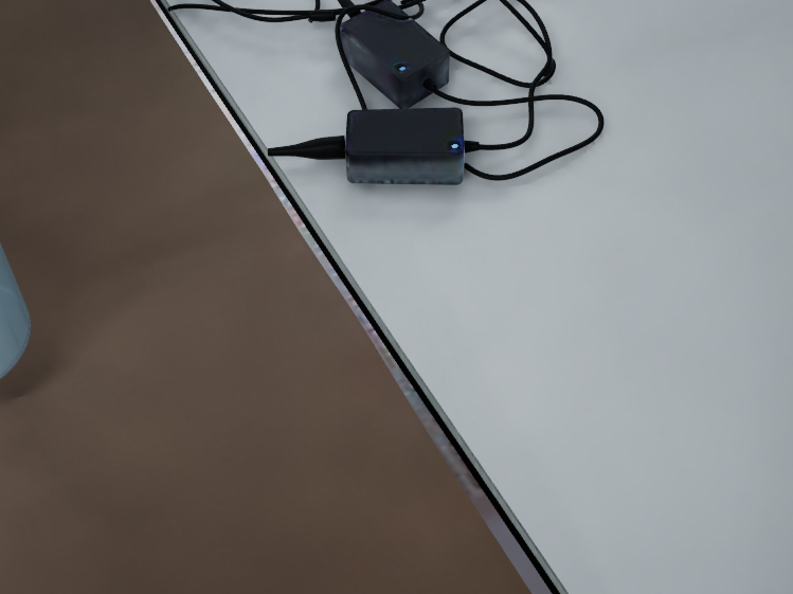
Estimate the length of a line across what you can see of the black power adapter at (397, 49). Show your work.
Real span: about 5.6 cm
Edge pixels: (369, 82), (419, 25)
Span in the image = sqrt((419 - 369)^2 + (82 - 25)^2) = 76 px
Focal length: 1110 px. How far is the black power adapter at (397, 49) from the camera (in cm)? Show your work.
Distance from the camera = focal length * real span / span in the image = 1110 * 5.6 / 76 = 81.8 cm
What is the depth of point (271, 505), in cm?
60.9
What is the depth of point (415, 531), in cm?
59.2
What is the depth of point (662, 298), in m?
0.682
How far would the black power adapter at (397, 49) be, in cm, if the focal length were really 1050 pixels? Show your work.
Distance from the camera = focal length * real span / span in the image = 1050 * 5.6 / 76 = 77.4 cm
